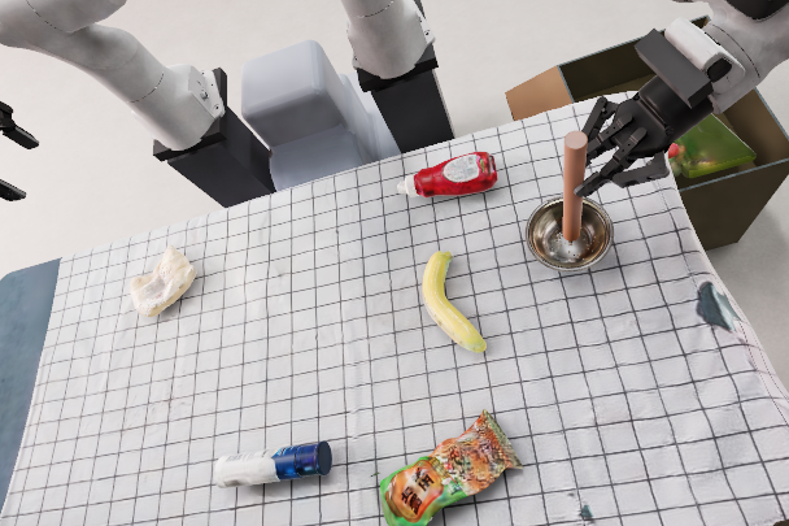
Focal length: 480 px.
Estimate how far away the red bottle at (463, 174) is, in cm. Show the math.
True span ≈ 14.6 cm
Edges: (414, 182), (495, 169)
Span in the image = √((495 - 414)² + (182 - 169)²) = 82 px
Distance = focal length · true span / span in the image = 480 · 14.6 / 82 = 85.5 cm
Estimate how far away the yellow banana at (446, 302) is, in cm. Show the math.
True span ≈ 16.1 cm
Edges: (430, 258), (464, 348)
Span in the image = √((464 - 430)² + (348 - 258)²) = 96 px
Distance = focal length · true span / span in the image = 480 · 16.1 / 96 = 80.5 cm
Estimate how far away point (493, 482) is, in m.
0.68
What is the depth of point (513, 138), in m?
0.89
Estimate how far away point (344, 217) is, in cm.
91.8
